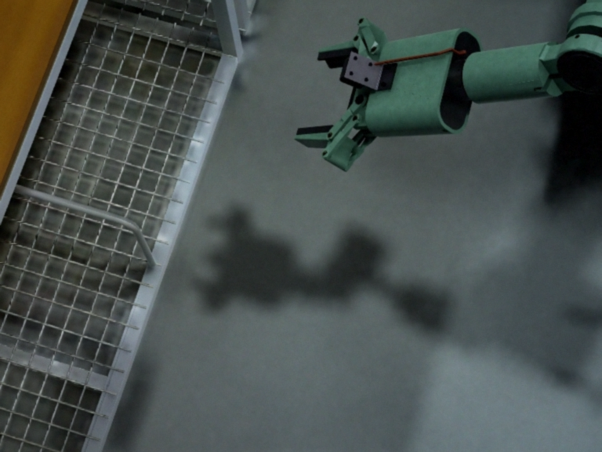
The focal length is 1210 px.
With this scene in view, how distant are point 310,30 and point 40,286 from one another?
1.971 ft

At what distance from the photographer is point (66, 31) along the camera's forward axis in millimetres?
1138

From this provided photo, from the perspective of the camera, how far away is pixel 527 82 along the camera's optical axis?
1.031 meters

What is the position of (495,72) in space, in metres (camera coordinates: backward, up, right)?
(-1.050, 0.133, 0.168)

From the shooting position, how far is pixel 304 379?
1.842 meters

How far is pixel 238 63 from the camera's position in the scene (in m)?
1.989

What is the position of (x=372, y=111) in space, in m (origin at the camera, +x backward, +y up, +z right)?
(-1.145, 0.108, 0.068)

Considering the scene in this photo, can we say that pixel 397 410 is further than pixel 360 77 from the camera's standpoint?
Yes

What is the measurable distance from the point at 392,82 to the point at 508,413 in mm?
831

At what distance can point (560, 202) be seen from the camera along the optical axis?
6.264ft

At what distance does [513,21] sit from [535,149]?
0.224m

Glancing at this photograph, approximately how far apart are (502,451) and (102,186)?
74.5cm

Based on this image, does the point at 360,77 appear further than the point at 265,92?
No

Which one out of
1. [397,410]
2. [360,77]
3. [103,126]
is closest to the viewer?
[360,77]

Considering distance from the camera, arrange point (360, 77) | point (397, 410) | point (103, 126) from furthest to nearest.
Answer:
point (103, 126)
point (397, 410)
point (360, 77)

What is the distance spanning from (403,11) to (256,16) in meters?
0.243

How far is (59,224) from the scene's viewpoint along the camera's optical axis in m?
1.920

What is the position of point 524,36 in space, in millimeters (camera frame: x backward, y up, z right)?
(-1990, 310, 367)

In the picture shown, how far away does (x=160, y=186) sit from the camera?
1.933m

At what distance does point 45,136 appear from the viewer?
6.436 feet

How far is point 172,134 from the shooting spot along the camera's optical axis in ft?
6.421

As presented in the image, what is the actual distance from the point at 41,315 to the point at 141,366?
0.178 metres

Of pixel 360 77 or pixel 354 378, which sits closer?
pixel 360 77
